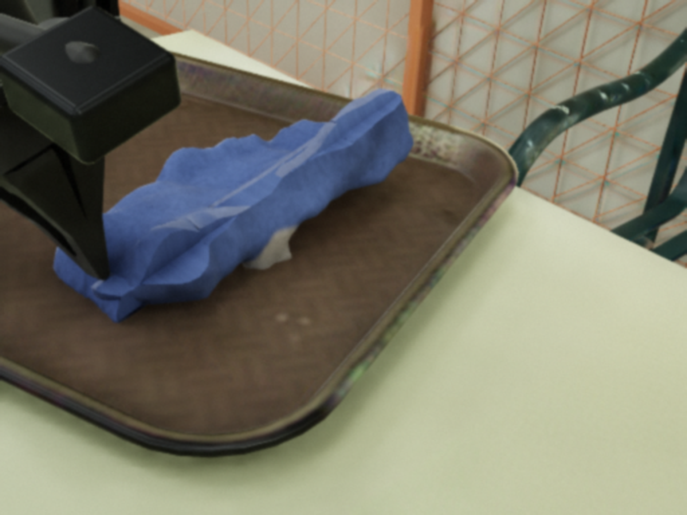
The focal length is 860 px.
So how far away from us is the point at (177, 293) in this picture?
The point at (177, 293) sits about 38.8 centimetres away.

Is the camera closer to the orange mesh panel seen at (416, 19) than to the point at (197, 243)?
no

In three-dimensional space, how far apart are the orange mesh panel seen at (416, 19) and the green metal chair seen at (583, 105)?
My estimate is 106.5 centimetres.

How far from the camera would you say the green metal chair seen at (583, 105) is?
I'd estimate 102.2 centimetres.

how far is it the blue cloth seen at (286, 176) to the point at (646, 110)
Approximately 140.8 centimetres.

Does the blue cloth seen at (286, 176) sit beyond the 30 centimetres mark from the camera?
yes

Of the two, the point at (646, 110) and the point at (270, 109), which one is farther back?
The point at (646, 110) is further.

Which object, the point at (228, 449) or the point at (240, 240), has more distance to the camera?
Probably the point at (240, 240).

